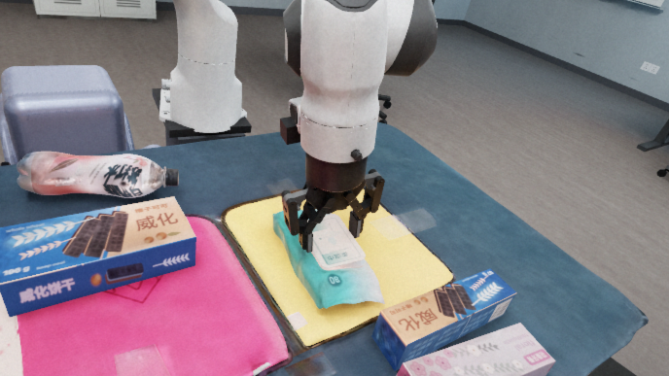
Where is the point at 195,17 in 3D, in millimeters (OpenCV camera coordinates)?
(-246, -302, 736)

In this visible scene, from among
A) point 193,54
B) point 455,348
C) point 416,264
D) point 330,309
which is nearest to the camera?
point 455,348

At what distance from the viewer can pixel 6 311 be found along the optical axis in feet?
1.498

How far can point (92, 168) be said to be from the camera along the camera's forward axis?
607 mm

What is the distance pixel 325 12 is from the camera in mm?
373

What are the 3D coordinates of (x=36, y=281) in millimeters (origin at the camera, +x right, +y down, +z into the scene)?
(-322, 101, 445)

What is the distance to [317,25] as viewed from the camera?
0.381 metres

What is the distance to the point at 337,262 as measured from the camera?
0.567 meters

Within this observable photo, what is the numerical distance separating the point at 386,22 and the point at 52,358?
0.477 metres

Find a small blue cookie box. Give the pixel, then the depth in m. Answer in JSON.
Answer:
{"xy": [443, 316], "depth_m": 0.521}

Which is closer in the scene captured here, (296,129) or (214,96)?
(296,129)

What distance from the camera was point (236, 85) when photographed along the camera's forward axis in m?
0.873

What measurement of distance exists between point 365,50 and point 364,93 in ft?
0.150

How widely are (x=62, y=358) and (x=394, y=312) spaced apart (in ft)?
1.196

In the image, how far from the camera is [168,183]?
25.71 inches

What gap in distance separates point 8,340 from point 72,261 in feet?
0.315

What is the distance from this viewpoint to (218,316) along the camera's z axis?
0.510m

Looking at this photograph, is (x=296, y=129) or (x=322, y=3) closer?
(x=322, y=3)
